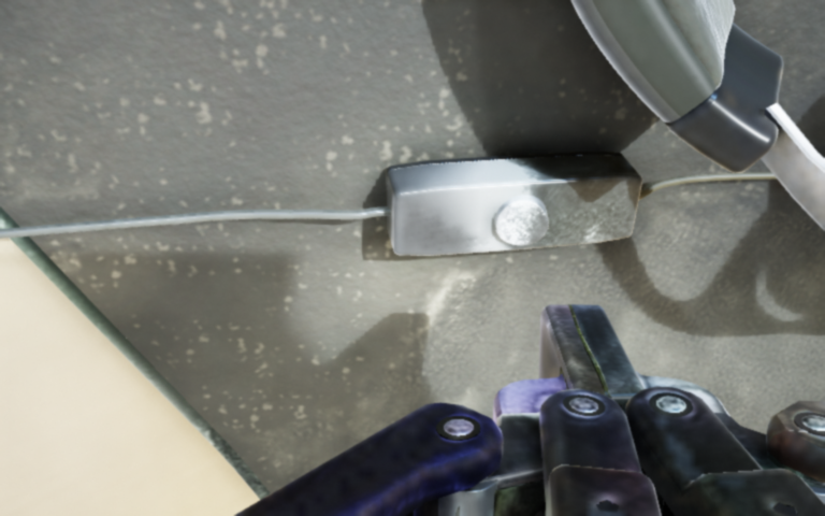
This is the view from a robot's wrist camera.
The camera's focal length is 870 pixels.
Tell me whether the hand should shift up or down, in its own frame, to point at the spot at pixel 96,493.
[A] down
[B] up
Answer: A
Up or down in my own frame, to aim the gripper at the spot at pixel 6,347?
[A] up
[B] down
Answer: B
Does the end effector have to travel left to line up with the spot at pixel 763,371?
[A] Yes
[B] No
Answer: B
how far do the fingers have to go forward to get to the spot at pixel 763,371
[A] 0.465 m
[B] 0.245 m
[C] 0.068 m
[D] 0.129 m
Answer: C
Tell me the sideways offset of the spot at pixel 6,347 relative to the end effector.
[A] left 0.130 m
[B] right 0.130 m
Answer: A
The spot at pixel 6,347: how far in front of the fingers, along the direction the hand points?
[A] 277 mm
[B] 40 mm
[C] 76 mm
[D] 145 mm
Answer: B
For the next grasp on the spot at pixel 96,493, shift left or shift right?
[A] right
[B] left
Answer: B
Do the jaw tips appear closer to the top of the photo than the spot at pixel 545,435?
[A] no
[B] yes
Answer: B
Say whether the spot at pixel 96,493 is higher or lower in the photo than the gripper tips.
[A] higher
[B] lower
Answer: B
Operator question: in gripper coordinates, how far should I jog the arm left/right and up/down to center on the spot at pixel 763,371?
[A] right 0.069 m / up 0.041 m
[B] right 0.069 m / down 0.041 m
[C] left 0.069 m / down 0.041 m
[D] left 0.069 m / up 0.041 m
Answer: B
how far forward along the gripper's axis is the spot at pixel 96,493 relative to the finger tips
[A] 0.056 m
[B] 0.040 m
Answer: A
